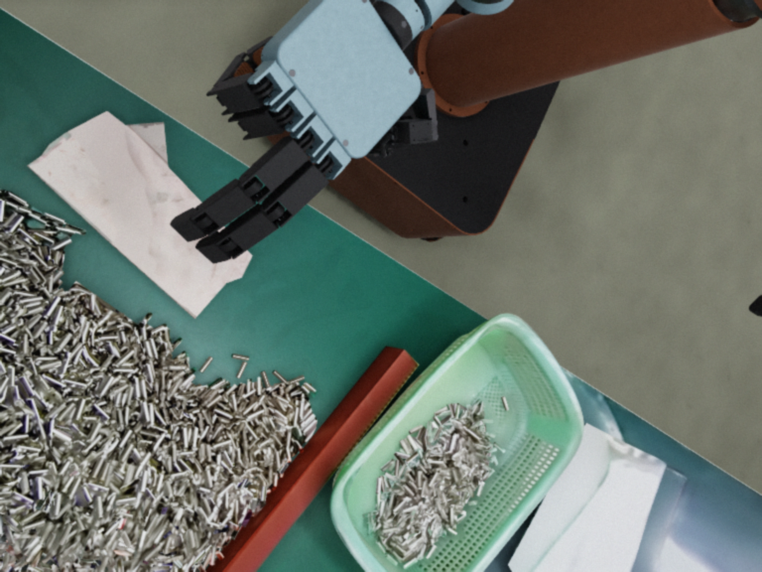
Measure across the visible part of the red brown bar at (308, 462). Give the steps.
True size ≈ 4.1 cm
Endpoints: (298, 454), (329, 479)
Size in the image = √((329 - 298)² + (479 - 454)²) = 40 px
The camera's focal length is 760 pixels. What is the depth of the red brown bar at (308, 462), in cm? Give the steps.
Depth = focal length × true size / size in the image = 760 × 4.1 / 40 = 77.9 cm
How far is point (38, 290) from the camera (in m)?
0.627
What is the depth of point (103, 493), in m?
0.644
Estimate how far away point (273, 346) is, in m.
0.770
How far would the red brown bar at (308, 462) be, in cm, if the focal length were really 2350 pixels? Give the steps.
Depth = focal length × true size / size in the image = 2350 × 4.1 / 40 = 240.9 cm
